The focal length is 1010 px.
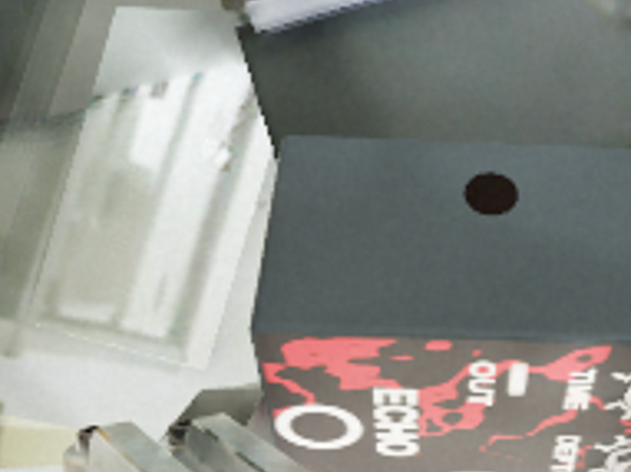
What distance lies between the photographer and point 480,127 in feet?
1.163

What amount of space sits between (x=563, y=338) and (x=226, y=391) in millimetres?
65

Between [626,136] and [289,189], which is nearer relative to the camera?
[289,189]

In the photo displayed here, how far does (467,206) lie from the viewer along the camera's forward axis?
189mm

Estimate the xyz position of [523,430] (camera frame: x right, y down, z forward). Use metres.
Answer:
(0.041, 0.038, 0.194)

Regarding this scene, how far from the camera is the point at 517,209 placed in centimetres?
18.7

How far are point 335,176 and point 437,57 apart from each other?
0.179 m

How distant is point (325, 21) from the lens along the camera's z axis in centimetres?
36.9

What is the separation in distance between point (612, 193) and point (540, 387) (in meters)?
0.040

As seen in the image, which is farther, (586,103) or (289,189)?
(586,103)

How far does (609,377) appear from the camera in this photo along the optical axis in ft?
0.582

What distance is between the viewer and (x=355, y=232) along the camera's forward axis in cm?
18.7

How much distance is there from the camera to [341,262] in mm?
184

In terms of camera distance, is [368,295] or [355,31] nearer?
[368,295]

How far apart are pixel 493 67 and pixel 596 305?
20.0 centimetres

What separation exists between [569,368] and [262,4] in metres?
0.222

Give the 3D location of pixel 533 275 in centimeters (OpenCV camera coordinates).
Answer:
(3.9, 0.7, 17.8)

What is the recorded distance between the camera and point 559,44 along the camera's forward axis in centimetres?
35.7

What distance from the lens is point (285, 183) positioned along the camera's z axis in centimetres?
19.6

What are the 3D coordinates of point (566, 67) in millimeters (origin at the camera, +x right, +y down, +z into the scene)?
(90, -61, 355)

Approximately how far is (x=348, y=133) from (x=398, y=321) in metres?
0.191
